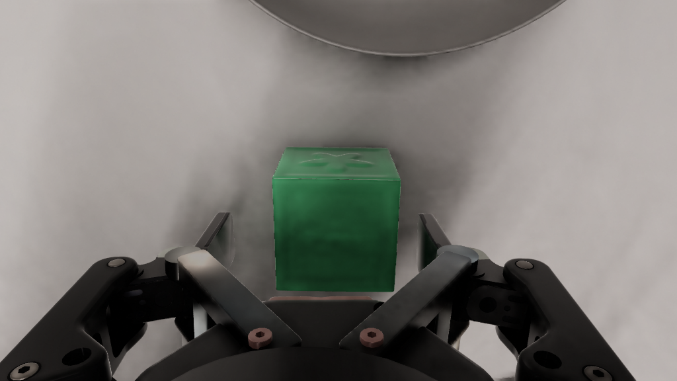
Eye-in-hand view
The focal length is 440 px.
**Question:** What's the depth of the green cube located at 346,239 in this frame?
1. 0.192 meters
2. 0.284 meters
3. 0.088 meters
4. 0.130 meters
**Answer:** 1. 0.192 meters

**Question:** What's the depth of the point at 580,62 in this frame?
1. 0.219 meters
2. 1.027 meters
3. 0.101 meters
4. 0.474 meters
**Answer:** 1. 0.219 meters

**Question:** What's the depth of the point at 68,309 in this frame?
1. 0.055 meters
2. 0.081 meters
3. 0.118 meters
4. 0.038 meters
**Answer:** 3. 0.118 meters

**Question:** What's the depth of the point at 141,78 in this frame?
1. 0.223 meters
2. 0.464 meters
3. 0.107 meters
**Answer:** 1. 0.223 meters

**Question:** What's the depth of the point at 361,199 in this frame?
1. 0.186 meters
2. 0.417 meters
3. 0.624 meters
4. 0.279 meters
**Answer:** 1. 0.186 meters

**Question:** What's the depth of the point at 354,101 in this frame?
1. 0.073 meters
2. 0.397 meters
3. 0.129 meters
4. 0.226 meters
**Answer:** 4. 0.226 meters

